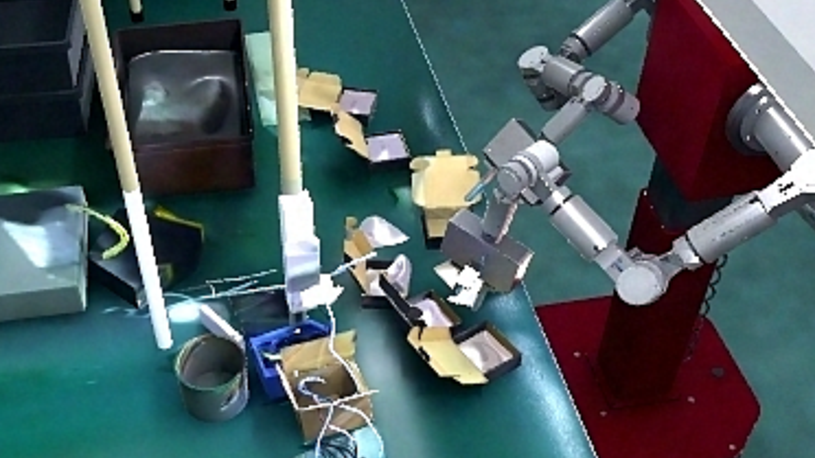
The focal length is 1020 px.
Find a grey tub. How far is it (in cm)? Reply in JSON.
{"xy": [217, 364], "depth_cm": 190.5}
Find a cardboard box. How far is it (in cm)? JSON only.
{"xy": [410, 318], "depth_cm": 183.3}
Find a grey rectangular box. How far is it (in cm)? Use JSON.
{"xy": [14, 237], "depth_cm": 209.1}
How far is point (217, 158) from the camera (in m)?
2.21
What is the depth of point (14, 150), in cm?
242.1
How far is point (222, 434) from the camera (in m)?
1.82
